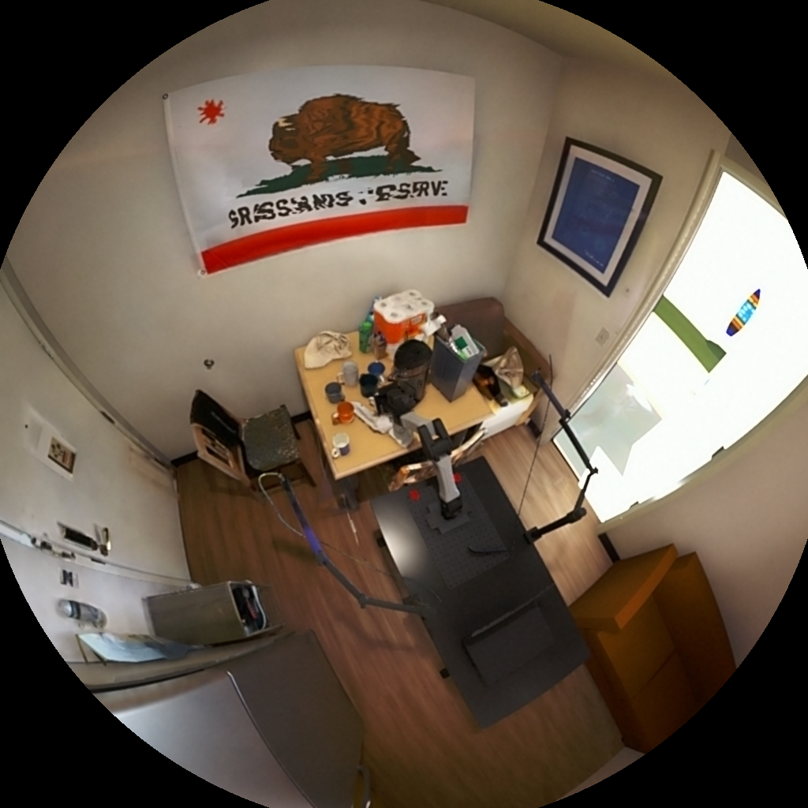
Tell me the width of the cream cloth bag at pixel (315, 357) in the real world. Give it in m. 0.28
Depth to the chair at pixel (263, 445), please. Give it in m. 1.67
Which is closer to the camera if you compare the crumpled paper bag at pixel (513, 377) and the grey bin at pixel (447, 362)? grey bin
From the camera, how far is the cream cloth bag at pixel (315, 357) in m? 1.64
